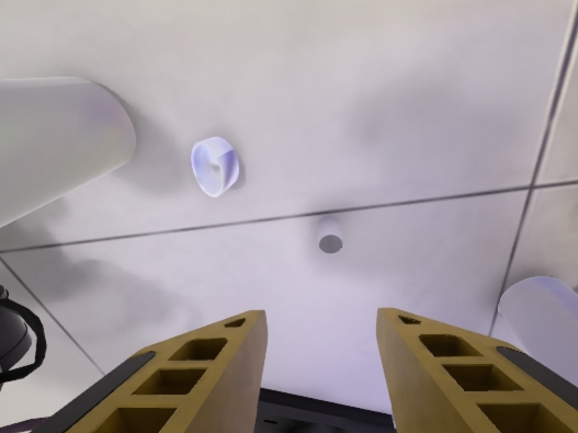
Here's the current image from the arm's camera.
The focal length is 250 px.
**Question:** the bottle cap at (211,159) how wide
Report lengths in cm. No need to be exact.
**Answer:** Approx. 3 centimetres

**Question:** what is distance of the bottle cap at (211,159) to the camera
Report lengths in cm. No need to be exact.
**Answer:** Approx. 16 centimetres

